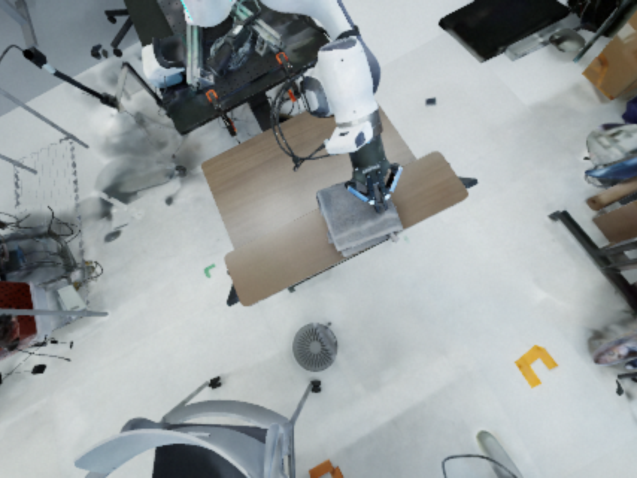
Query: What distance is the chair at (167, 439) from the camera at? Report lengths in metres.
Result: 0.75 meters
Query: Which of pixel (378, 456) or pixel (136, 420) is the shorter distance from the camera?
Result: Pixel (136, 420)
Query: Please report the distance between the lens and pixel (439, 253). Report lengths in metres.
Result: 1.52 meters
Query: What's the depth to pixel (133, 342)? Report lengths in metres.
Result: 1.59 meters
